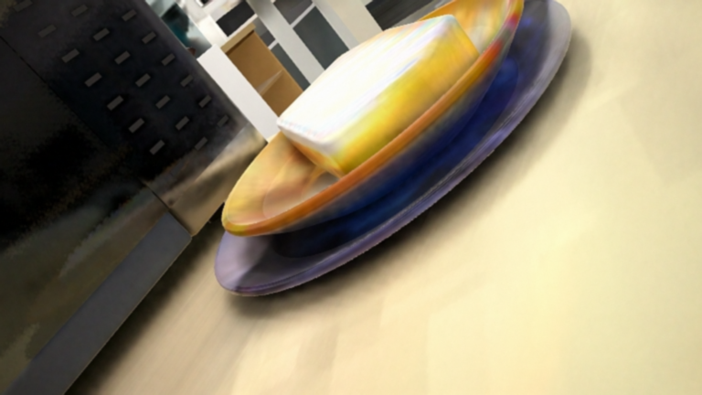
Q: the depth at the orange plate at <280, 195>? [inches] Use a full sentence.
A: The orange plate at <280, 195> sits 15.7 in from the camera.
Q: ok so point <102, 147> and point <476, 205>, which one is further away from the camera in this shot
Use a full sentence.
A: Measured from the camera, the farther of point <102, 147> and point <476, 205> is point <102, 147>.
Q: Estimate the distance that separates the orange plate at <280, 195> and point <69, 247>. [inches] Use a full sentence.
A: The distance separating the orange plate at <280, 195> and point <69, 247> is roughly 5.4 in.
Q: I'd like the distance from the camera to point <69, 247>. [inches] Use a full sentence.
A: The camera is separated from point <69, 247> by 15.3 in.
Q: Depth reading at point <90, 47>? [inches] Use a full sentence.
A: Looking through the camera, point <90, 47> is about 17.3 in away.
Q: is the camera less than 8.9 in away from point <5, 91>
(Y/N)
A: N.
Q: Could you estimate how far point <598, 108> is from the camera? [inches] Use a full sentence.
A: The distance between the lens and point <598, 108> is 10.3 in.
